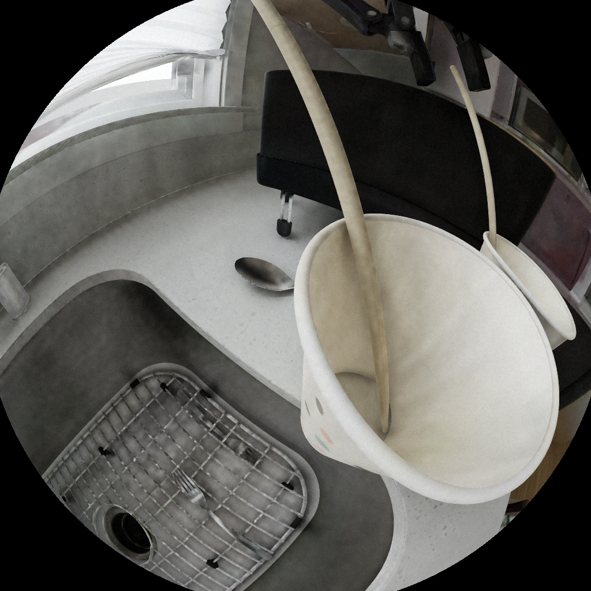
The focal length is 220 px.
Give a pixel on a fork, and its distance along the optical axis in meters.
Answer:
(195, 497), 0.188 meters

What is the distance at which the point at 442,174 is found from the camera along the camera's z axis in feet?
0.407

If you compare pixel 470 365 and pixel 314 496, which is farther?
pixel 314 496

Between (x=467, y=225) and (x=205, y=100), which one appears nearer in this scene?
(x=467, y=225)

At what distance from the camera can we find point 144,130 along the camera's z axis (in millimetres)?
223

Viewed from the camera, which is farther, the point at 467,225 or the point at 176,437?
the point at 176,437

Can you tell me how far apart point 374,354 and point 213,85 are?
1.850ft

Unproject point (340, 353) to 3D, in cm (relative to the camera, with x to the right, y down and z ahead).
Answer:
(2.6, 3.3, 11.9)

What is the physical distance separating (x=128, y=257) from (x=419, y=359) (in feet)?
0.985

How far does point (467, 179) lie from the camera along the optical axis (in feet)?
0.375

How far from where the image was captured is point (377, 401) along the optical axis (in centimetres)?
12.2

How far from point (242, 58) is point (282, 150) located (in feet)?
1.298

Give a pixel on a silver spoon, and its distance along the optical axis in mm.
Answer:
[253,273], 193 mm

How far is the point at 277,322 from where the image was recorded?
168mm

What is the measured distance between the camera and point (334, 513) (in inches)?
6.31

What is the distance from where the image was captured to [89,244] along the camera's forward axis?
0.216 metres

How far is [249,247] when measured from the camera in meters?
0.234

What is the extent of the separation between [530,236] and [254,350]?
1.225 meters

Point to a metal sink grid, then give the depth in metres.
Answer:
(285, 486), 0.221 metres

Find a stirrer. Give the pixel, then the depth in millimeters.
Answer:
(482, 148), 70 millimeters

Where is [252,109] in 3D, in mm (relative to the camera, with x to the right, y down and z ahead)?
(-97, -419, 352)

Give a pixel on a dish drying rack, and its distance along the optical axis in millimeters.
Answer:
(290, 183), 201 millimeters
